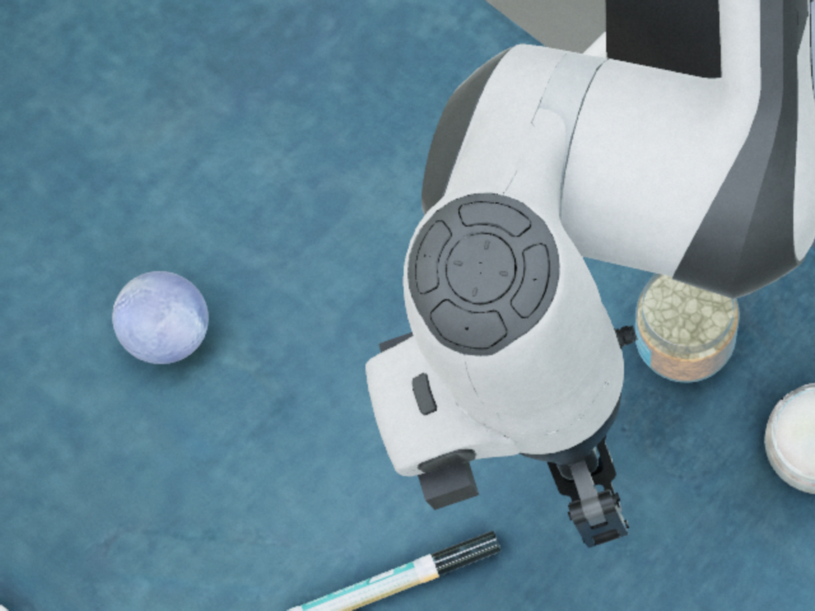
Query: Does the purple ball measure wider than 0.09 m across?
1) Yes
2) No
Result: 2)
